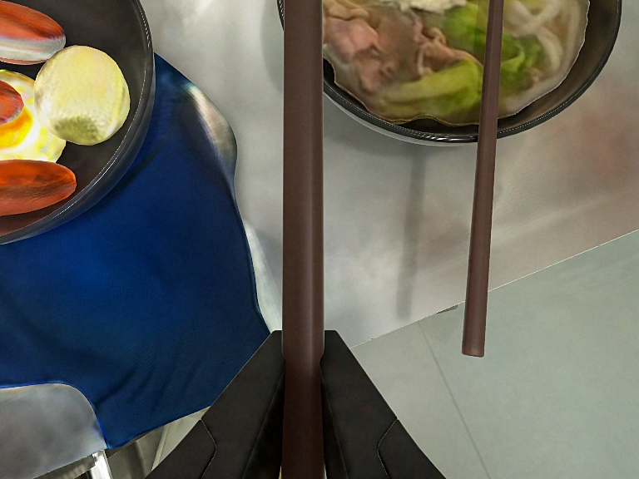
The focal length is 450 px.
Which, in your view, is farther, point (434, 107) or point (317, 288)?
point (434, 107)

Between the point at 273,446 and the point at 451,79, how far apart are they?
22.3 centimetres

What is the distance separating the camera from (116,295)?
11.48 inches

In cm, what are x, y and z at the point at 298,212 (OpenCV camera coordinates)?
(-0.4, -0.6, 9.3)

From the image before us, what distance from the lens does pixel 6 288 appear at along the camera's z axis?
294 millimetres

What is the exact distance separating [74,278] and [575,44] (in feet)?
1.120

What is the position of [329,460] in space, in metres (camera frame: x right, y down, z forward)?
(0.002, 0.043, 0.086)

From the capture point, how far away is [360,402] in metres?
0.079

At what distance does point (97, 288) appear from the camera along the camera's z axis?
0.961 ft

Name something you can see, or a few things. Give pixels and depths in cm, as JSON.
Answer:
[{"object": "sausage", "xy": [40, 180], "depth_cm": 26.8}, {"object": "long dark brown chopstick", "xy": [304, 308], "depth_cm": 9.3}]

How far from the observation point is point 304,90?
0.094 m

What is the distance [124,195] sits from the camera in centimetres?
30.4

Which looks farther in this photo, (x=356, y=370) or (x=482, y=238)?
(x=482, y=238)

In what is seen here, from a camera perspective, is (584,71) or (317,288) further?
(584,71)

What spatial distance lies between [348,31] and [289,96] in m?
0.185

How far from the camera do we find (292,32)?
0.094 metres

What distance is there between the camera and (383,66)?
25.3cm
